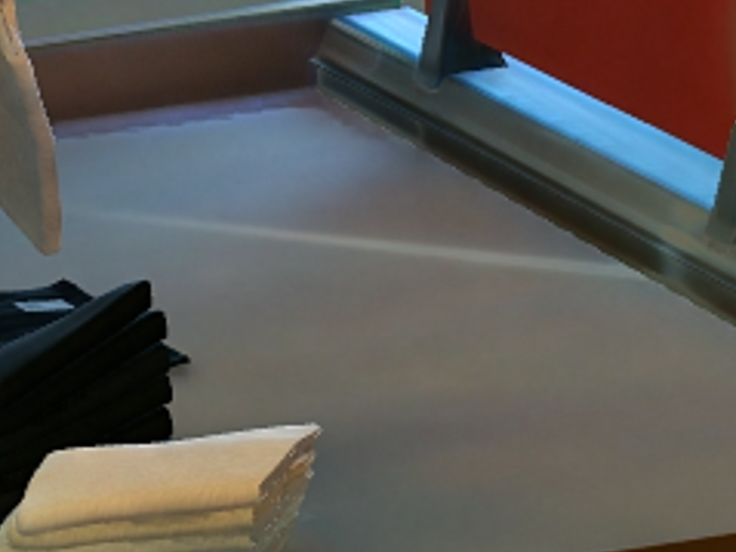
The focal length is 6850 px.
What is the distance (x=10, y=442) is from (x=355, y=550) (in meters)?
0.243

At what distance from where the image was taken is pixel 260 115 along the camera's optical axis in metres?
5.526

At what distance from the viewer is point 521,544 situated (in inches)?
162.94

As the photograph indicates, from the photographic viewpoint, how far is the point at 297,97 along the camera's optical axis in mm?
5590

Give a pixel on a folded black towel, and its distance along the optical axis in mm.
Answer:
(155, 393), 4286 mm

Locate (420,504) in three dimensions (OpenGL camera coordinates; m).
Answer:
(0.033, -0.142, -4.254)

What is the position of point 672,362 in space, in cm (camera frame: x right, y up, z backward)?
(20.3, -5.8, -457.1)

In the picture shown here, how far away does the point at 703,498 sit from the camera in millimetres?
4213

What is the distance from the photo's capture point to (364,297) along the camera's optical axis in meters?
4.839

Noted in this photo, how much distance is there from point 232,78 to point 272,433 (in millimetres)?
1590

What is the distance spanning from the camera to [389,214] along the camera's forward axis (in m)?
5.110

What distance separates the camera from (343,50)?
556.9 cm

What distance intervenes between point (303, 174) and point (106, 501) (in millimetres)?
1344

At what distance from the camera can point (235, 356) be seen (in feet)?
15.395
